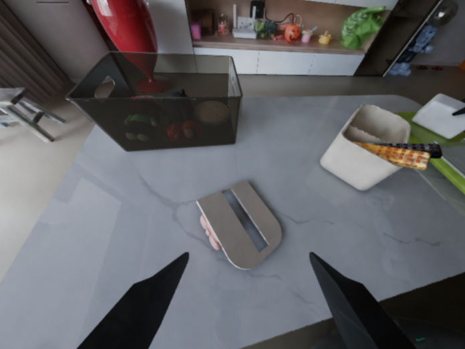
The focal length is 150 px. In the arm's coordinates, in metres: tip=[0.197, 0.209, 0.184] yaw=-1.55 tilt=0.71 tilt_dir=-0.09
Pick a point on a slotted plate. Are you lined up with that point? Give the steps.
Slotted plate: pixel (230, 237)
Going straight down, the gripper lands at: (240, 261)
Offset right in the image ≈ -0.018 m
Offset up in the image ≈ 0.032 m
Image right, in the arm's axes = (cos(yaw), sin(yaw)) = (cos(-1.55), sin(-1.55)) = (0.021, -1.000)
Image up, in the arm's axes = (-sin(yaw), cos(yaw)) = (1.000, 0.021)
Move = offset right × image right + offset up × image up = -0.018 × (0.021, -1.000) + 0.032 × (1.000, 0.021) = (0.032, 0.019) m
Target = tip + move = (0.197, 0.209) + (0.032, 0.019) = (0.229, 0.228) m
Distance to move = √(0.032² + 0.019²) = 0.037 m
Lined up (within 0.02 m)? 0.037 ≥ 0.02, so no
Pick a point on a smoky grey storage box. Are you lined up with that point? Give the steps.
Smoky grey storage box: pixel (210, 110)
Going straight down, the gripper lands at: (240, 261)
Offset right in the image ≈ -0.073 m
Offset up in the image ≈ 0.244 m
Image right, in the arm's axes = (cos(yaw), sin(yaw)) = (cos(-1.55), sin(-1.55)) = (0.021, -1.000)
Image up, in the arm's axes = (-sin(yaw), cos(yaw)) = (1.000, 0.021)
Move = offset right × image right + offset up × image up = -0.073 × (0.021, -1.000) + 0.244 × (1.000, 0.021) = (0.242, 0.078) m
Target = tip + move = (0.197, 0.209) + (0.242, 0.078) = (0.439, 0.287) m
Distance to move = √(0.242² + 0.078²) = 0.254 m
Lined up (within 0.02 m)? 0.254 ≥ 0.02, so no
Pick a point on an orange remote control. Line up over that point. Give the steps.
Orange remote control: pixel (407, 158)
Going straight down, the gripper lands at: (240, 261)
Offset right in the image ≈ 0.286 m
Offset up in the image ≈ 0.149 m
Image right, in the arm's axes = (cos(yaw), sin(yaw)) = (cos(-1.55), sin(-1.55)) = (0.021, -1.000)
Image up, in the arm's axes = (-sin(yaw), cos(yaw)) = (1.000, 0.021)
Move = offset right × image right + offset up × image up = 0.286 × (0.021, -1.000) + 0.149 × (1.000, 0.021) = (0.155, -0.283) m
Target = tip + move = (0.197, 0.209) + (0.155, -0.283) = (0.352, -0.074) m
Distance to move = √(0.155² + (-0.283)²) = 0.323 m
Lined up before the move (within 0.02 m)? 0.323 ≥ 0.02, so no
